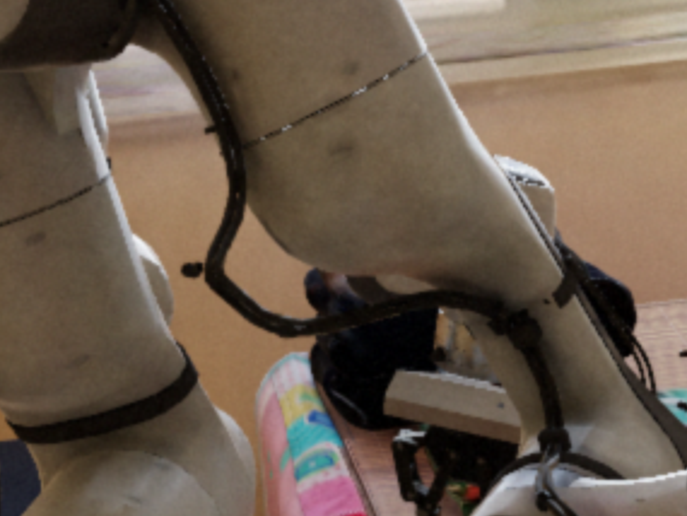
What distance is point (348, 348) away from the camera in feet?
6.897

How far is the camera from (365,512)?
1.874 meters

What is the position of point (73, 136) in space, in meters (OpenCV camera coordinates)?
(-0.135, -0.061, 0.926)

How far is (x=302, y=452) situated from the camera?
2.067 meters

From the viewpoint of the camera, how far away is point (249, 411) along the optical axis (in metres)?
2.771

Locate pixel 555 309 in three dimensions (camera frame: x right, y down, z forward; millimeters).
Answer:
(109, 27, 951)

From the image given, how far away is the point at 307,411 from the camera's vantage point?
216.6cm

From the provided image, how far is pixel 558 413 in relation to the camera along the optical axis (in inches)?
37.24

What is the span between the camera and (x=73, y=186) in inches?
36.22

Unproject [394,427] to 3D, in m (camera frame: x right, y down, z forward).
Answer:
(0.058, 0.193, 2.096)

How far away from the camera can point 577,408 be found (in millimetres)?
970

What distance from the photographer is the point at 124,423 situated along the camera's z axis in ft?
3.241
